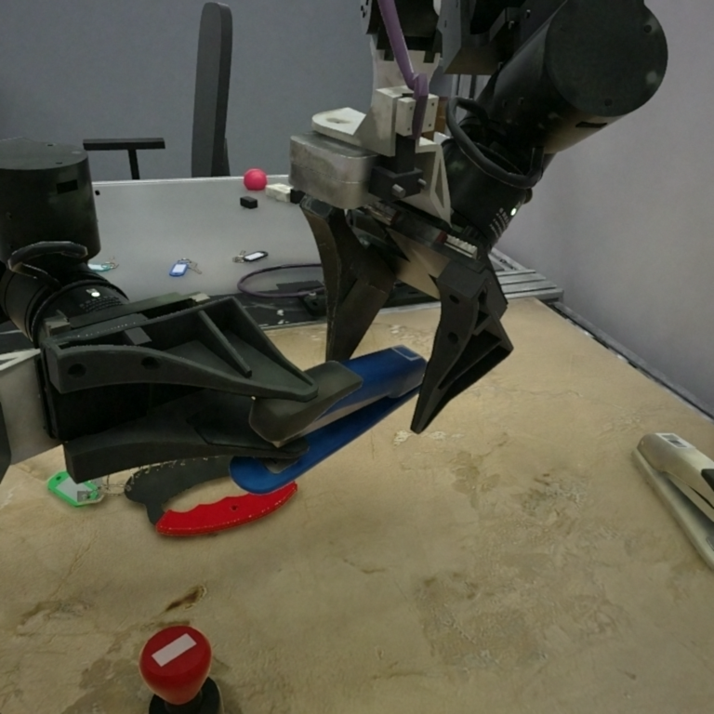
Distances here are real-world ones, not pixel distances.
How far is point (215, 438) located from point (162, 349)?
54 millimetres

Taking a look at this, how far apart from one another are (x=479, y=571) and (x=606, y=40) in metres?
0.349

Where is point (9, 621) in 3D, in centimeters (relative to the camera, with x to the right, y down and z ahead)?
(-22.8, 17.4, 38.7)

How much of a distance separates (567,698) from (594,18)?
37.0cm

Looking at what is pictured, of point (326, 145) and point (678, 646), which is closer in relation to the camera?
point (326, 145)

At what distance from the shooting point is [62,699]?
34.5 centimetres

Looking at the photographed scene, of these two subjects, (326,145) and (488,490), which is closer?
(326,145)

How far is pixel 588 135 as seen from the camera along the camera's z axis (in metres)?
0.284

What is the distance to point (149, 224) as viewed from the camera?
1071mm

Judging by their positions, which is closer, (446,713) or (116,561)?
(446,713)

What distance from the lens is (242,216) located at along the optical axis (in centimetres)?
113.8

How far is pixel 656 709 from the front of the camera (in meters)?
0.356

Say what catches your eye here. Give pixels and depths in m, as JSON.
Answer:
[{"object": "keyring holder", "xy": [151, 495], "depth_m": 0.481}]

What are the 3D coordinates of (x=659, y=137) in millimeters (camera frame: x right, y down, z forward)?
(354, -258, 690)

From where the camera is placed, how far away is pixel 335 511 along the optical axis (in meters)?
0.484

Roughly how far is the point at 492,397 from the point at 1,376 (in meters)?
0.481

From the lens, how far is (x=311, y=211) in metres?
0.321

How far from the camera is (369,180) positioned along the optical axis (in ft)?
0.835
